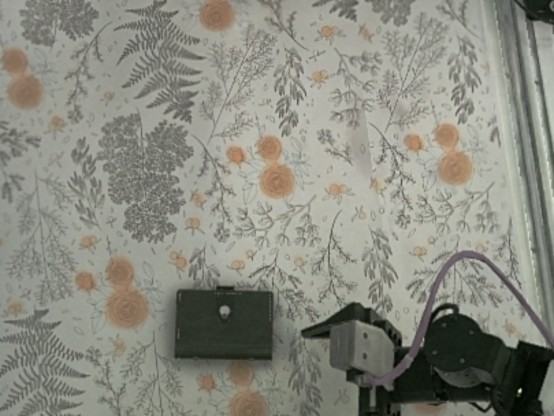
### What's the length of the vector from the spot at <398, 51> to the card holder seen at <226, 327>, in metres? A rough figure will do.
0.4 m

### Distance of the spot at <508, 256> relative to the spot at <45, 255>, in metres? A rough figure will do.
0.5 m

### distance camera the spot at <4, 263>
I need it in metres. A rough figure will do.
1.5 m

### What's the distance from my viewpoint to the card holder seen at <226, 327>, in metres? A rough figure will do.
1.4 m

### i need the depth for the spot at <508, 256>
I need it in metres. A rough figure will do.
1.5 m

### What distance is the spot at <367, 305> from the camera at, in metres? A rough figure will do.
1.5 m

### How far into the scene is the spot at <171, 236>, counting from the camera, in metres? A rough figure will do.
1.5 m

